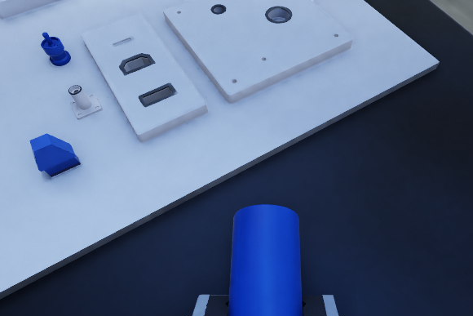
The blue block sits on which side of the fingers, left or right? Relative to my fingers, the blue block is on my left.
Forward gap along the gripper's axis between gripper tips and the blue stepped cylinder at [58, 52] (centimetres)? Projected onto the approach axis, the distance from the fingertips to the blue stepped cylinder at [58, 52] comes to 14.1 cm.
How far should I advance the hand so its fingertips are level with the blue block (centimetres)? Counting only the direction the gripper points, the blue block is ahead of the jaw tips by 6.7 cm.
